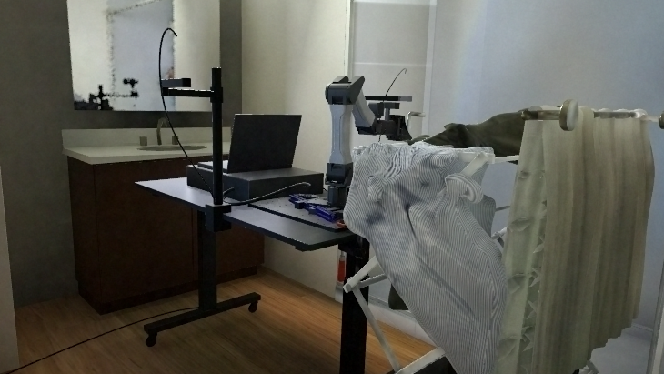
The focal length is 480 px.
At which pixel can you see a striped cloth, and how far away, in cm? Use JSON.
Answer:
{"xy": [435, 247], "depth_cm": 92.4}

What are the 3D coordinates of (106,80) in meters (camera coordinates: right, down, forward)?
(-1.267, -0.599, 2.701)

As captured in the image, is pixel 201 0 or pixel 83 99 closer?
pixel 83 99

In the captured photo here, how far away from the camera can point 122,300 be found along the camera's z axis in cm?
257.6

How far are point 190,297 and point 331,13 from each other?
178.8 cm

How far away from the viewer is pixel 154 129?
115.08 inches

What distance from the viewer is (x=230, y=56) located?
10.548 ft

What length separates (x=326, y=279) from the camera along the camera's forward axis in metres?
2.856

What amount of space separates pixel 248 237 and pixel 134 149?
850mm

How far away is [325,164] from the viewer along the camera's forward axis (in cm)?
276.1

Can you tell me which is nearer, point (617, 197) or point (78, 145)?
point (617, 197)

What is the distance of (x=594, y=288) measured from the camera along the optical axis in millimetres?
1087

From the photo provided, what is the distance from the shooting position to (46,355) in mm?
2110

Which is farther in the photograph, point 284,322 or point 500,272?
point 284,322

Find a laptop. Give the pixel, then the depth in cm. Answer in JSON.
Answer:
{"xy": [281, 135], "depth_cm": 200.0}

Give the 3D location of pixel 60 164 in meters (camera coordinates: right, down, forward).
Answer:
(-1.477, -0.123, 2.608)

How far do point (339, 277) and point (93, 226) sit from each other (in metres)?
1.537

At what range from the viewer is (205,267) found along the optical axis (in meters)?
2.318

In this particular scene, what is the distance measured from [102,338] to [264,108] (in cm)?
164.0
